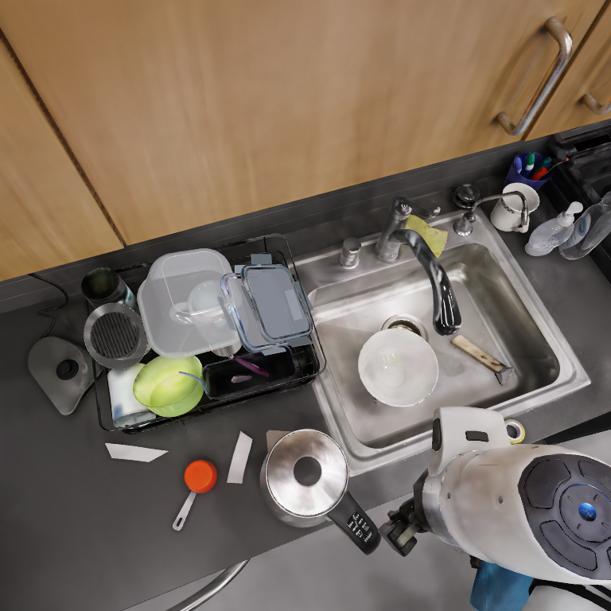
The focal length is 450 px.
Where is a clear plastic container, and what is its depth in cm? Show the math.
Location: (180, 304)
Endpoints: (179, 251), (196, 354)
Size in the image = √((196 − 179)² + (354 − 251)²) = 104 px
True size ≈ 17.4 cm
Depth = focal length × true size / size in the image = 450 × 17.4 / 104 = 75.3 cm
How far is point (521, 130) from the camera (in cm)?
44.2
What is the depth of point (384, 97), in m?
0.388
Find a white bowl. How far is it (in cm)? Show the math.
Location: (408, 366)
Endpoints: (358, 367), (438, 367)
Size in the image = 438 − 358 = 80 px
True size ≈ 17.7 cm
Depth = focal length × true size / size in the image = 450 × 17.7 / 80 = 99.6 cm
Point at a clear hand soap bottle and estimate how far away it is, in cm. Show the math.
Location: (551, 235)
Endpoints: (526, 252), (574, 217)
Size in the image = √((574 − 526)² + (252 − 217)²) = 59 px
True size ≈ 13.0 cm
Depth = focal length × true size / size in the image = 450 × 13.0 / 59 = 99.2 cm
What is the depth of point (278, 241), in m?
1.049
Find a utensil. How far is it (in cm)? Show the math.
Location: (500, 367)
Endpoints: (457, 336), (509, 377)
Size in the image = √((509 − 457)² + (377 − 336)²) = 66 px
True size ≈ 15.0 cm
Depth = focal length × true size / size in the image = 450 × 15.0 / 66 = 102.3 cm
